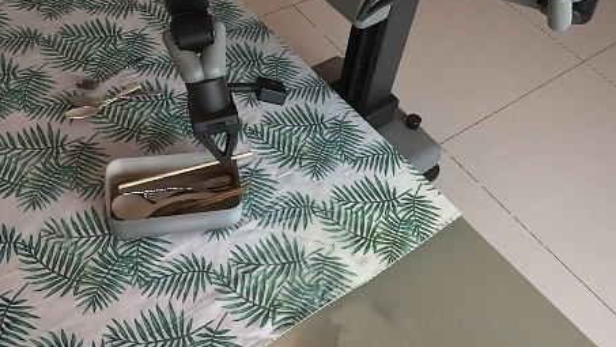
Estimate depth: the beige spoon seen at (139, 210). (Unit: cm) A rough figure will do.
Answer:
101
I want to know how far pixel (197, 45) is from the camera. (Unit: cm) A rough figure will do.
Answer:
82
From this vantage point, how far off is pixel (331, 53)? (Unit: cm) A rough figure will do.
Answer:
211
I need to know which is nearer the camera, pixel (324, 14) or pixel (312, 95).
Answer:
pixel (312, 95)
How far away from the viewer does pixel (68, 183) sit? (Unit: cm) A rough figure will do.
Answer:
104
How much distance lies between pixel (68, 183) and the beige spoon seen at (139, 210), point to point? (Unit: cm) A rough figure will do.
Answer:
14
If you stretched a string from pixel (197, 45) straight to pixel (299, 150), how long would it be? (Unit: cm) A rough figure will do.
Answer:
37
